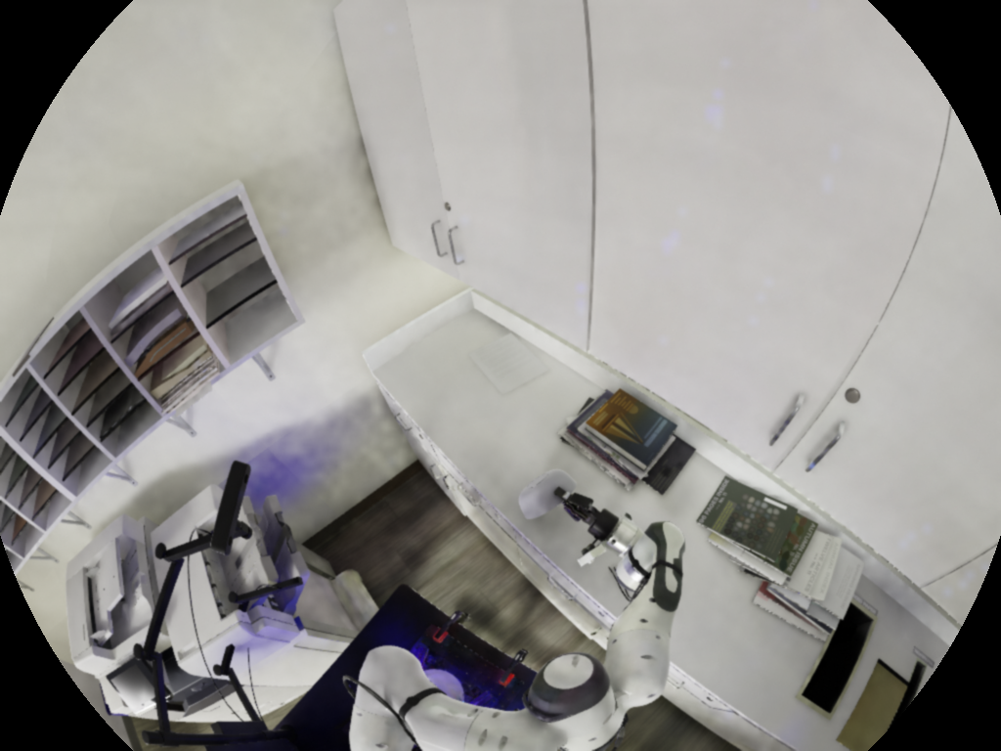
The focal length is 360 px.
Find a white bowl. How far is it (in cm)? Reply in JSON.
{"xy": [538, 506], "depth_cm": 87.8}
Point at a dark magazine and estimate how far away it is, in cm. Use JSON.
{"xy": [772, 520], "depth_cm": 78.3}
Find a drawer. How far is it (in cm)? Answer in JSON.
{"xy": [504, 527], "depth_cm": 112.8}
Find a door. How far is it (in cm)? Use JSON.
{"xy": [405, 211], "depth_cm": 102.4}
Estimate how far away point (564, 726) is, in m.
0.310
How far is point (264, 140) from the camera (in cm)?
76.4
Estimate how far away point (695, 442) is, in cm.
103.9
